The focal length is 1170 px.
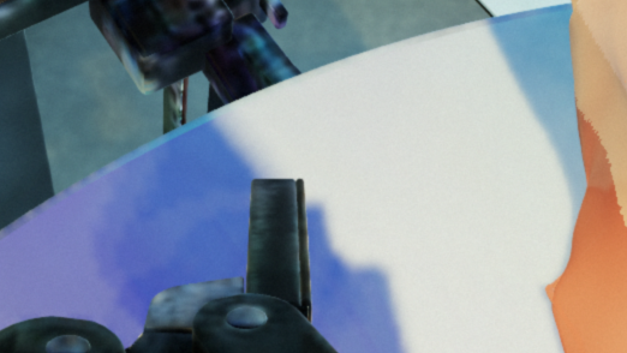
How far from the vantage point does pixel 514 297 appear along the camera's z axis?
1.190 feet

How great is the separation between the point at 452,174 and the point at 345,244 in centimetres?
4.3

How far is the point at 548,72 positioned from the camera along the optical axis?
1.315 ft

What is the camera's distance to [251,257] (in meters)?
0.139

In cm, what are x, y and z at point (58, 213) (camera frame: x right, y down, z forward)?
(-7.8, 1.1, 35.5)

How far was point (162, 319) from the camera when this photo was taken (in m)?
0.129

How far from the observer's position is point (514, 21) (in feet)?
1.340

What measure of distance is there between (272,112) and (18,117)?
424 mm

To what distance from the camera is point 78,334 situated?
4.59 inches

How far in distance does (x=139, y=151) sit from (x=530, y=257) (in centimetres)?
12.6

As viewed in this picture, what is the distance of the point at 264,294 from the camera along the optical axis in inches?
5.14

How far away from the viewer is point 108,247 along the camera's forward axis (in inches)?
13.87

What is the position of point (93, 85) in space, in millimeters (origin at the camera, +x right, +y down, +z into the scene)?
(-299, -124, 1584)

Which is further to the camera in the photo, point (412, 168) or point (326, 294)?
point (412, 168)

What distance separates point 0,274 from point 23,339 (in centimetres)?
23.8

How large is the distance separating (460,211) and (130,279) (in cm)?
10.6

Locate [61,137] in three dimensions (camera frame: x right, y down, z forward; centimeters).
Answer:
(-33.4, -5.2, 154.3)

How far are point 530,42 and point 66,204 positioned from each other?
165mm

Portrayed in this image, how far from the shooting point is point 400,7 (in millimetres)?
1699

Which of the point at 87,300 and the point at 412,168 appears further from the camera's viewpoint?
the point at 412,168
